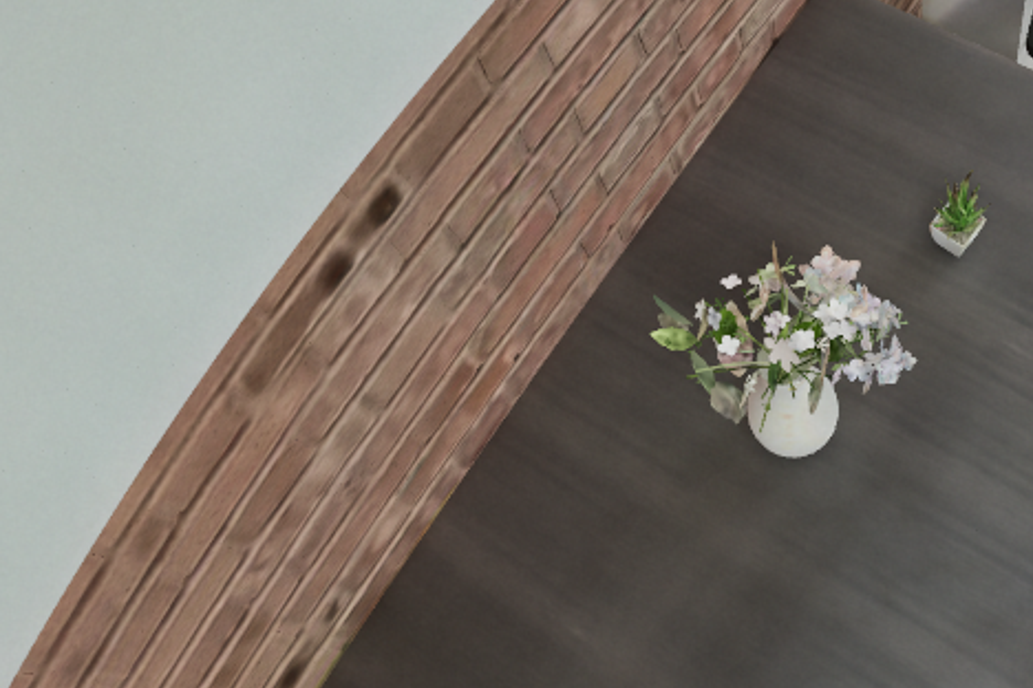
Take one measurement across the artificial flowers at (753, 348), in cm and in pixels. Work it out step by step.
Actual size ≈ 20.3 cm
Edge pixels: (686, 378), (873, 295)
Apparent size = √((873 − 686)² + (378 − 295)²) = 205 px
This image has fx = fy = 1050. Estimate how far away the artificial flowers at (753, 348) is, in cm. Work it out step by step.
Depth = focal length × actual size ÷ apparent size = 1050 × 20.3 ÷ 205 = 104.0 cm
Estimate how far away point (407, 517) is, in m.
1.236
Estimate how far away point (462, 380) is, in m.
1.188
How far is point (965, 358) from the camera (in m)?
1.243
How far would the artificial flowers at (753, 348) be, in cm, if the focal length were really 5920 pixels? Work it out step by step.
Depth = focal length × actual size ÷ apparent size = 5920 × 20.3 ÷ 205 = 586.2 cm
